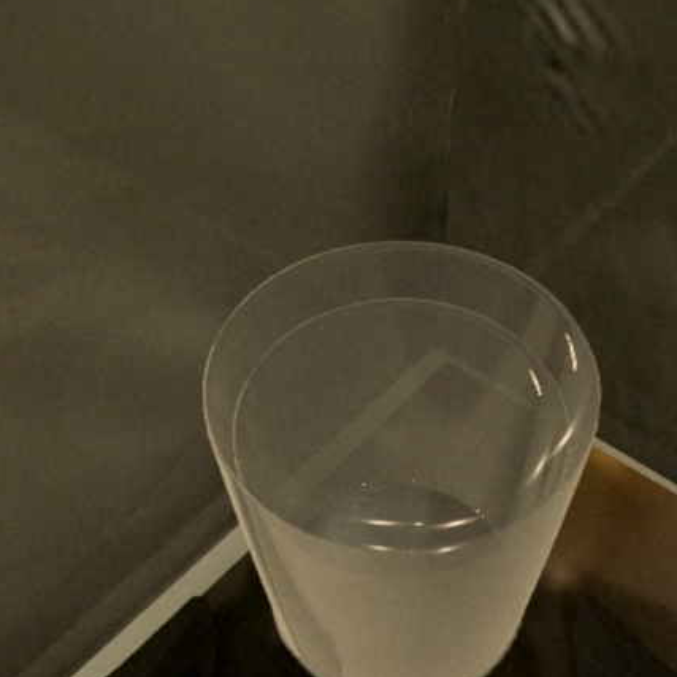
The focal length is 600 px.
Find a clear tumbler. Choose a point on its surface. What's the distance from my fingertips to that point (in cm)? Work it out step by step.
Where the fingertips would meet: at (395, 620), depth: about 12.5 cm
Clear tumbler: at (455, 425), depth: about 7.9 cm
Ahead = object depth - fingertip depth = 7.9 - 12.5 = -4.6 cm
Right of the fingertips: about 0.8 cm
Down from the fingertips: about -4.7 cm
Distance = sqrt(ahead^2 + right^2 + down^2) = sqrt((-4.6)^2 + 0.8^2 + (-4.7)^2) = 6.6 cm
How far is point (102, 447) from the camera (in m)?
0.12
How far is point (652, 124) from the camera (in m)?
0.13
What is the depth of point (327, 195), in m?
0.15
